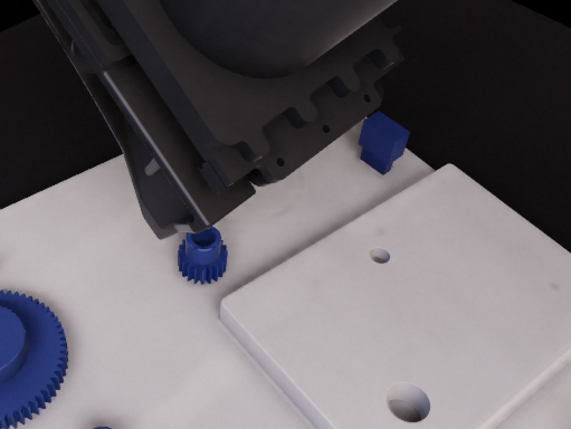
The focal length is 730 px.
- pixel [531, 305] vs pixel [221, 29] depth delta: 5.9 inches
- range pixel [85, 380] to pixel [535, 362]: 7.2 inches
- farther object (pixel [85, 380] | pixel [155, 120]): Pixel [85, 380]
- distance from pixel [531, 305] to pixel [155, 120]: 7.9 inches
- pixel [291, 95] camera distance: 7.9 inches
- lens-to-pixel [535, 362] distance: 12.1 inches
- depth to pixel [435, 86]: 18.2 inches
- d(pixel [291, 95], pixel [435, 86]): 11.0 inches
